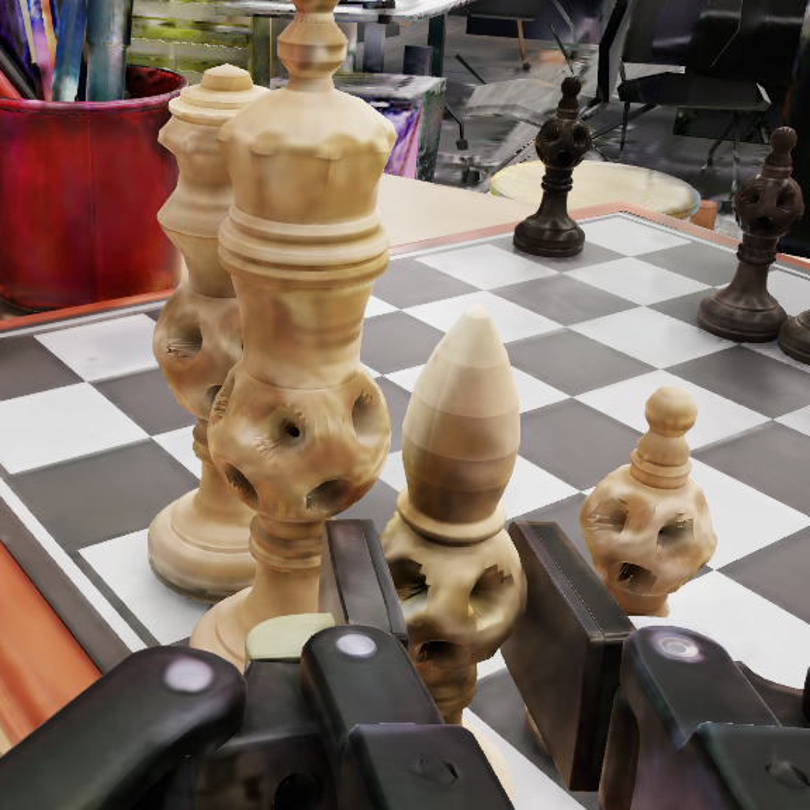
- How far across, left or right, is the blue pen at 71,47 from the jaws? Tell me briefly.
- From here, 8.5 cm left.
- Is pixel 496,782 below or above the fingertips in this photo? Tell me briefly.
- Pixel 496,782 appears below the fingertips in the photo.
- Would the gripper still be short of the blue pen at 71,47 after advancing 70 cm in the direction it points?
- no
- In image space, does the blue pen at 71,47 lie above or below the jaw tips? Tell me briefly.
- In the 2D image, the blue pen at 71,47 is above the jaw tips.
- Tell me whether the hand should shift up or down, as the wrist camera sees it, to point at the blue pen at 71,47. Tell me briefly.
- Up, toward the blue pen at 71,47.
